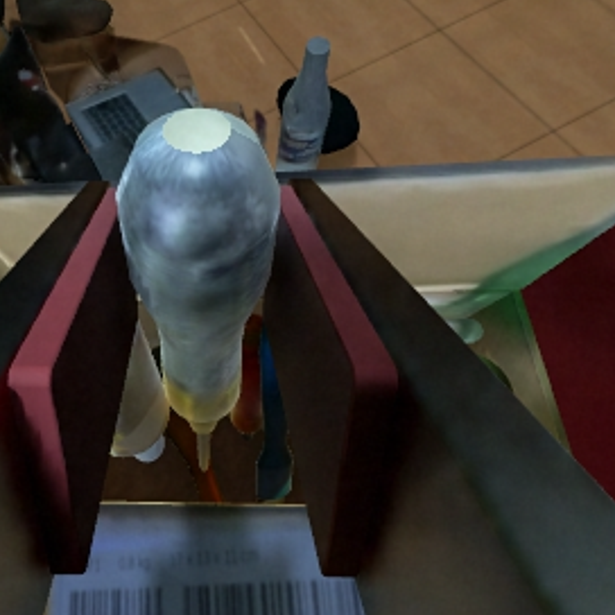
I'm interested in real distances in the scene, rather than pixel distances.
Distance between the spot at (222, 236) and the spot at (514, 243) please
10 cm.
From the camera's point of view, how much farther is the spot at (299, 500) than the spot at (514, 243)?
11 cm.
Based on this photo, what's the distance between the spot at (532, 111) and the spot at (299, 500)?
126 cm.
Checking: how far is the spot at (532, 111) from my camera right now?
123 cm.
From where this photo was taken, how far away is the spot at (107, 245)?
5 cm.
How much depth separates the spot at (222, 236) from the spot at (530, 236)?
8 cm.
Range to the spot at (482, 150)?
118 cm.
